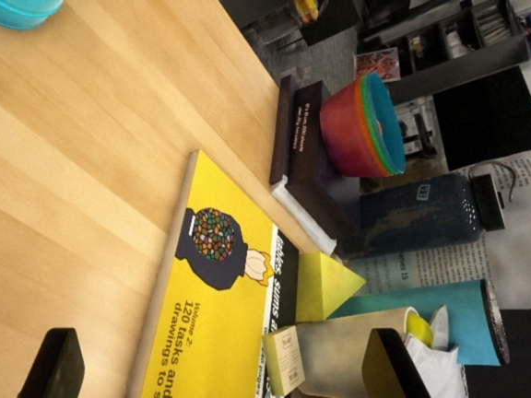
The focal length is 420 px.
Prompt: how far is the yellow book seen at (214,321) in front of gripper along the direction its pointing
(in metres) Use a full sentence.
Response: Along where the gripper points, the separation between its tips and the yellow book seen at (214,321) is 0.135 metres.

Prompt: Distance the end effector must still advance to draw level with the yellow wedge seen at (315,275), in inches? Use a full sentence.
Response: The approach depth from the fingertips to the yellow wedge seen at (315,275) is about 10.0 inches.

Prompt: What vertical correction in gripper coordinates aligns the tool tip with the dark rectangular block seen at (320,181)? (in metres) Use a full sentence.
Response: The up/down offset of the dark rectangular block seen at (320,181) from the tool axis, in gripper coordinates, is 0.107 metres down.

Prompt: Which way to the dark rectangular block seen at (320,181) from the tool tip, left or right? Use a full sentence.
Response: In the photo, the dark rectangular block seen at (320,181) is found to the right of the gripper.

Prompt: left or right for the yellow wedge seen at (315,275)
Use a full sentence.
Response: For alignment with the yellow wedge seen at (315,275), the direction of travel is right.

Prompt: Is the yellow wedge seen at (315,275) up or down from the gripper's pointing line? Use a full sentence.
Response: In the gripper's own frame, pointing straight at the yellow wedge seen at (315,275) requires the gripper to move down.

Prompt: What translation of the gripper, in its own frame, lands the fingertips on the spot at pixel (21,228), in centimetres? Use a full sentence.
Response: In the tool frame, the offset from the fingertips to the spot at pixel (21,228) is 10.8 centimetres left, 2.7 centimetres down and 9.1 centimetres forward.

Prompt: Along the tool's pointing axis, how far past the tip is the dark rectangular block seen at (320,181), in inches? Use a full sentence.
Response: The approach-axis offset between the TCP and the dark rectangular block seen at (320,181) is 12.0 inches.

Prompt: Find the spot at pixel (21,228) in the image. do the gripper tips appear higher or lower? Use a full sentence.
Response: The gripper tips are lower in the image.

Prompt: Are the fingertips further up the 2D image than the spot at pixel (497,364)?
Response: Yes.

